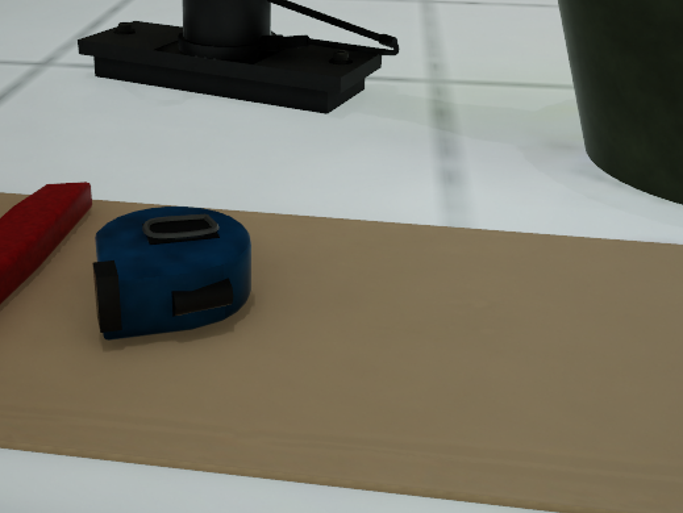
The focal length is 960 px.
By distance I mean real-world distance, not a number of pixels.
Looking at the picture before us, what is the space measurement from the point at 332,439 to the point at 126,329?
9.6cm

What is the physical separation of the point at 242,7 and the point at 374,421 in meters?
0.40

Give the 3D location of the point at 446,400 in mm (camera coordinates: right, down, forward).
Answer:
(36, 50, 334)

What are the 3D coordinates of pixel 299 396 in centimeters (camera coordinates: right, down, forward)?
(-1.5, 4.9, 33.2)

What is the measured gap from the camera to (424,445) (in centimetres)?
31.1

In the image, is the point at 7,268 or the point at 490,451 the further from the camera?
the point at 7,268

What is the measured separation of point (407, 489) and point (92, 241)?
21.2 cm

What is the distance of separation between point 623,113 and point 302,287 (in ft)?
0.71

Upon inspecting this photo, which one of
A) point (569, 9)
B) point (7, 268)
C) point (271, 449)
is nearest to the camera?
point (271, 449)

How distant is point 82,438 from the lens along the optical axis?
1.001ft

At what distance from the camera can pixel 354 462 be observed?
0.30 meters

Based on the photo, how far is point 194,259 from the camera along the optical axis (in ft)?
1.19

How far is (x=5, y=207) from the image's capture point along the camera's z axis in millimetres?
468

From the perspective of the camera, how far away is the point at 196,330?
1.211ft

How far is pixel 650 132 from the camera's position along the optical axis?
0.51 metres

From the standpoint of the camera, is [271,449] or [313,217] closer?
[271,449]

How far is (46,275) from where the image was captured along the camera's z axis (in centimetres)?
40.5
